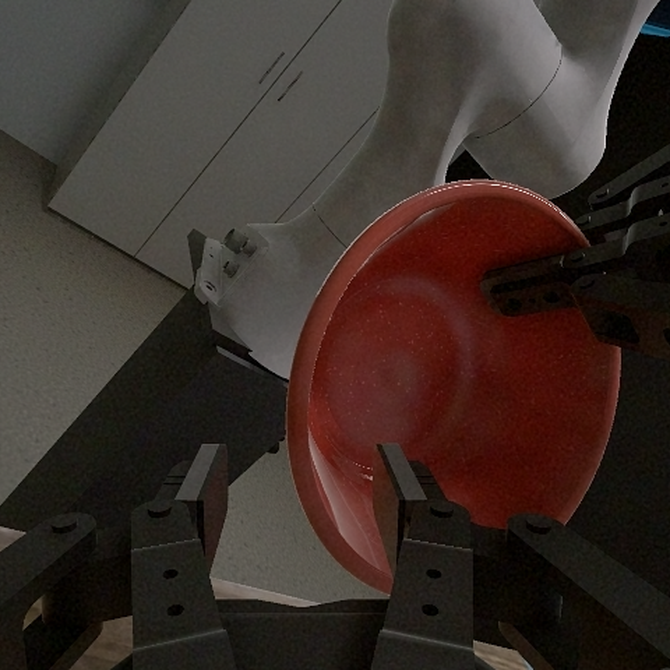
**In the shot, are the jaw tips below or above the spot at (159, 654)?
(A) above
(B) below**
(A) above

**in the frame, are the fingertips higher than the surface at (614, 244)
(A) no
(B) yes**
(A) no

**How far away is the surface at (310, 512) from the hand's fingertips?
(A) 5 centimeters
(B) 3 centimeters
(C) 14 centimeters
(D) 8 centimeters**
(B) 3 centimeters

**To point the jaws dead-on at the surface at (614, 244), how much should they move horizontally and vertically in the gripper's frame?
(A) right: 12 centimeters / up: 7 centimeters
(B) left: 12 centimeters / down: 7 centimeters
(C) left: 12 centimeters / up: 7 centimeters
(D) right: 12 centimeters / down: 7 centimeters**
(A) right: 12 centimeters / up: 7 centimeters

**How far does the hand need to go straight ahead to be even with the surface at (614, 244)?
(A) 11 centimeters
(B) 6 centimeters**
(B) 6 centimeters

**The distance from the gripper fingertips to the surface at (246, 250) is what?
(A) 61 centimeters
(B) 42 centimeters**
(B) 42 centimeters

